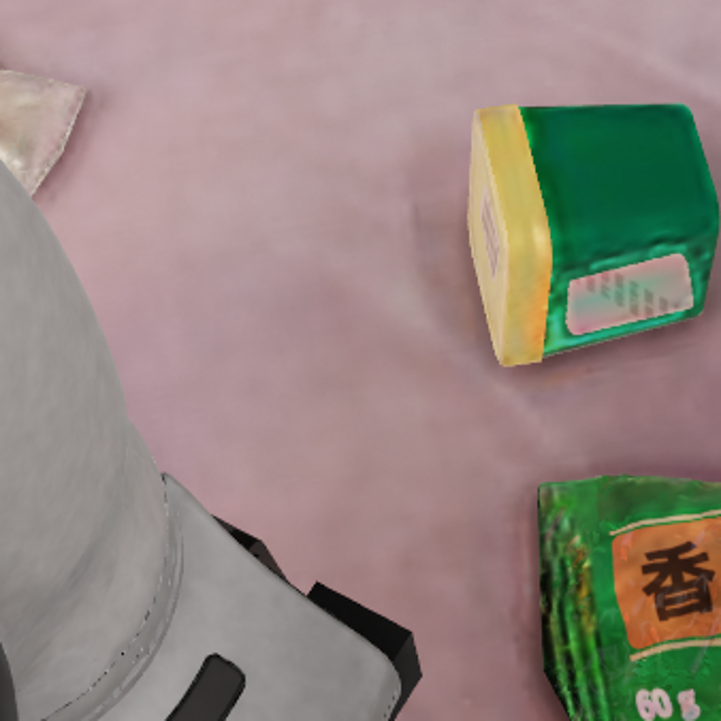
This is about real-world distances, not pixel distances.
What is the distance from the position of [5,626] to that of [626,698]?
39.6 cm

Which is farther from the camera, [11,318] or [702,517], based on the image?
[702,517]

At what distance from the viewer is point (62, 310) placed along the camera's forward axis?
412 mm

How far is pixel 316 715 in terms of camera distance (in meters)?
0.489

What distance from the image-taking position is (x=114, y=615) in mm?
470

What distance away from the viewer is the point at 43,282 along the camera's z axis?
1.325ft

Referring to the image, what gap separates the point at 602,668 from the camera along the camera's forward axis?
0.794 m

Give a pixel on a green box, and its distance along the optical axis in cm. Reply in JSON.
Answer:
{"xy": [609, 252], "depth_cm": 82.6}

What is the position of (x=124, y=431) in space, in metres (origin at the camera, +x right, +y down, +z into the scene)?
(-0.044, 0.013, 0.450)

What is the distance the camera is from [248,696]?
0.489m

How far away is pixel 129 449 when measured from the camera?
18.88 inches

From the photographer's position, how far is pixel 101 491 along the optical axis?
0.438m

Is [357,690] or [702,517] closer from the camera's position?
[357,690]

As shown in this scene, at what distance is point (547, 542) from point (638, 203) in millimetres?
121

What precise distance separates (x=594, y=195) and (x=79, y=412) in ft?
1.406

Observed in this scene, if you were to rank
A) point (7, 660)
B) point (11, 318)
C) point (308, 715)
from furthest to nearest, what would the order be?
point (308, 715) → point (7, 660) → point (11, 318)

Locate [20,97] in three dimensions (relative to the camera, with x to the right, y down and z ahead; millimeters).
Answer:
(-138, -107, 965)

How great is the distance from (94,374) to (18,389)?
3.1 cm
